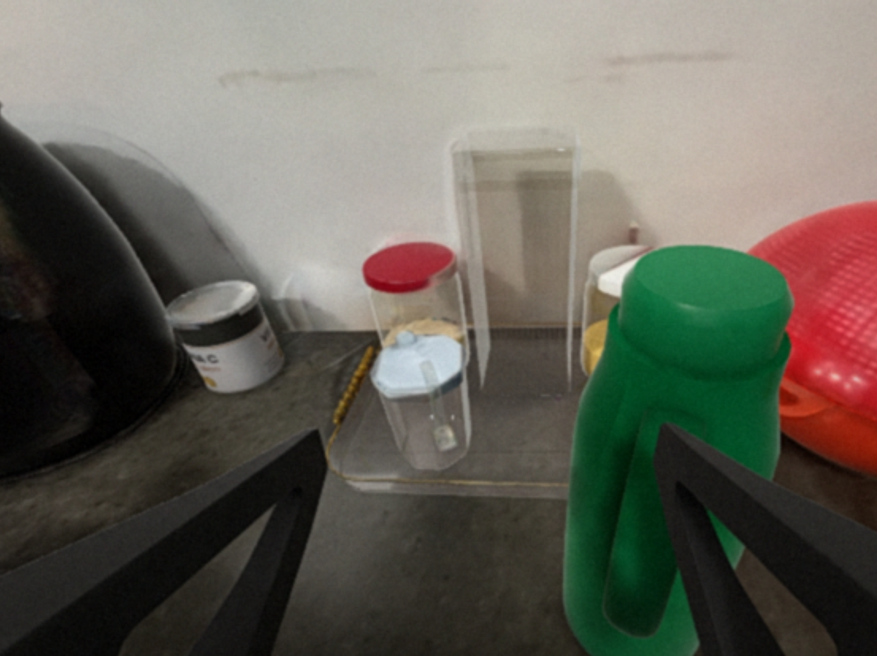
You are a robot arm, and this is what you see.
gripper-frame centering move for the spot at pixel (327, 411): 19.9 cm to the left / 23.2 cm down.
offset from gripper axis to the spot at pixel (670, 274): 6.6 cm to the right / 2.3 cm up.
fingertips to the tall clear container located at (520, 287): 30.6 cm.
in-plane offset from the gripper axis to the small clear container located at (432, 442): 6.1 cm to the left / 18.9 cm down.
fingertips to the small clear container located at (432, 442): 28.7 cm.
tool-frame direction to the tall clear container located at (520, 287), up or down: Down.
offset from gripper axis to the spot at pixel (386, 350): 10.4 cm to the left / 12.1 cm down.
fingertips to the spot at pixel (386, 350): 30.0 cm.
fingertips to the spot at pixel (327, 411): 43.3 cm.
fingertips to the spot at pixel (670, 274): 9.6 cm.
